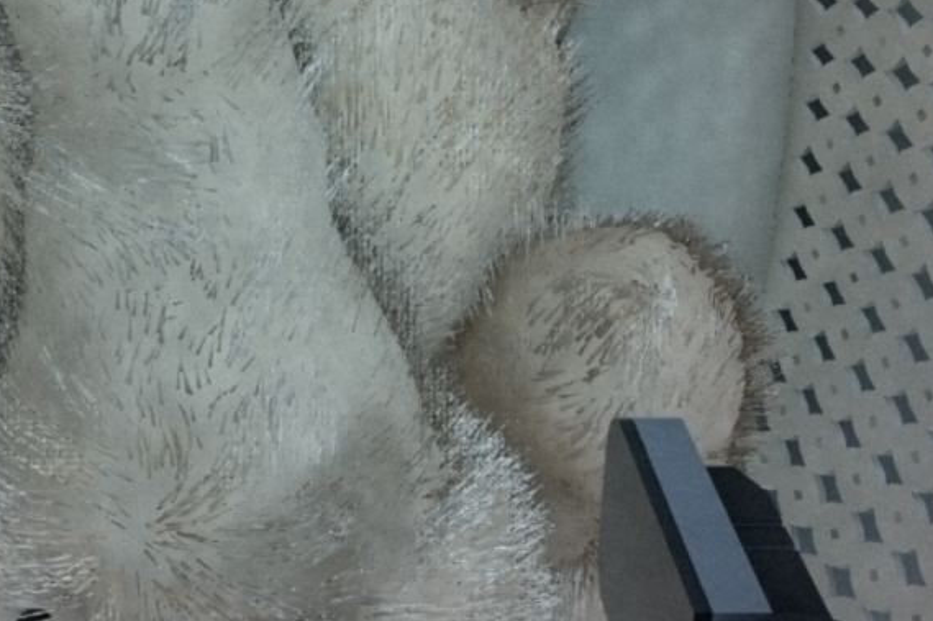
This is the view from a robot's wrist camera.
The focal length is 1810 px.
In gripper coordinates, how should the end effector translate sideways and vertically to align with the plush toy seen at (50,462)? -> 1.9 cm to the left / 1.2 cm down
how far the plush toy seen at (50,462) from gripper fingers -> roughly 3.1 cm
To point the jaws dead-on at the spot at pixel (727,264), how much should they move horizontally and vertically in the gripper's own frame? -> 7.9 cm to the right / 1.3 cm down
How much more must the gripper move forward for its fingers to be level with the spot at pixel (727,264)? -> roughly 8.2 cm
